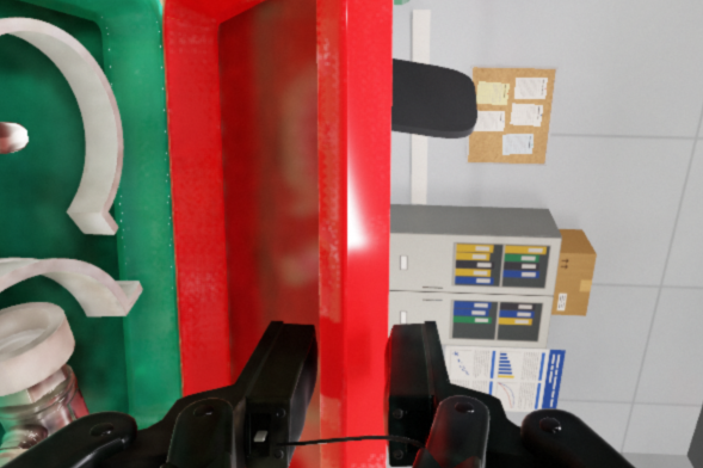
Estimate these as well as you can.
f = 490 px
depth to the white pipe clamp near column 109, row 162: 30.4 centimeters
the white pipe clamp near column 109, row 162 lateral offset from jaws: 16.2 centimeters to the left
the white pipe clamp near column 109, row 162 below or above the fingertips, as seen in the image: above
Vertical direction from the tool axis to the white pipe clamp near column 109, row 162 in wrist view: up
